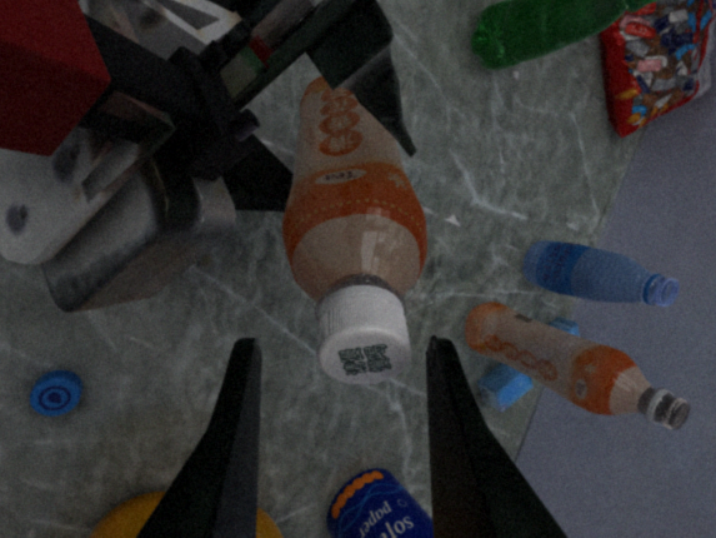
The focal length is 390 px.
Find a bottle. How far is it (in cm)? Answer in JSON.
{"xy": [514, 333], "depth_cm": 43.1}
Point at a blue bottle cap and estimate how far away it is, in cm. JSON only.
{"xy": [49, 394], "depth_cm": 29.5}
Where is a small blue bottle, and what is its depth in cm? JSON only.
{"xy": [546, 268], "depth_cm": 47.6}
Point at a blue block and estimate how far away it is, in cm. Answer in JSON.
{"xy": [502, 395], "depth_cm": 50.5}
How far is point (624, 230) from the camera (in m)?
0.596
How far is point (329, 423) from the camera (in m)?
0.436
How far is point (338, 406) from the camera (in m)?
0.436
